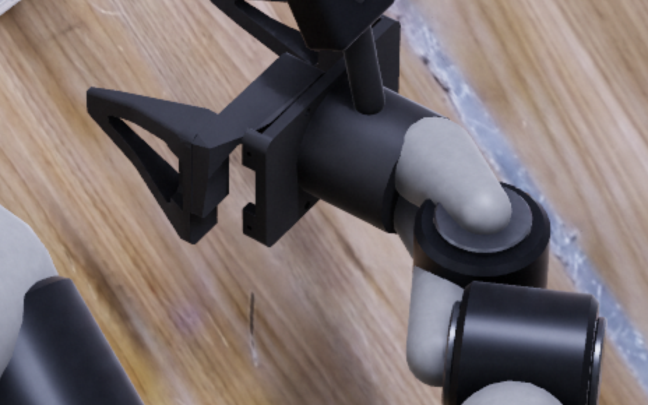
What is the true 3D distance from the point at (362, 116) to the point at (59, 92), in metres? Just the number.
0.20
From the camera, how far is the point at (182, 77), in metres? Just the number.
1.93
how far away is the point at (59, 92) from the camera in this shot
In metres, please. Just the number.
1.88
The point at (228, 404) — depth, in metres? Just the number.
1.86
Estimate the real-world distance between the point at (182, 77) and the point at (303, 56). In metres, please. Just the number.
0.11
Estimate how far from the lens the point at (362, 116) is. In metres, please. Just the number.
1.74
